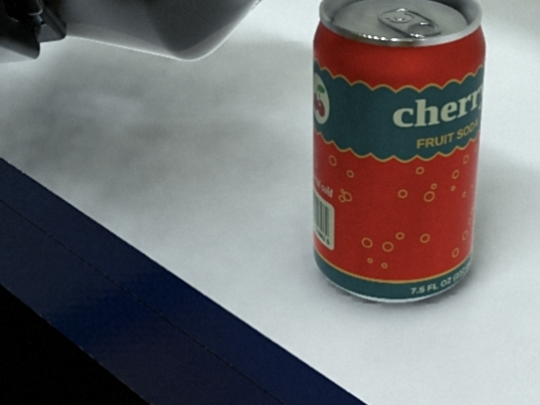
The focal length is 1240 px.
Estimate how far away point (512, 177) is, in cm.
51.2
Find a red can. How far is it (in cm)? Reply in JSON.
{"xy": [382, 56], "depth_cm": 38.6}
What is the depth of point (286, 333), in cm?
41.6
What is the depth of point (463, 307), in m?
0.43
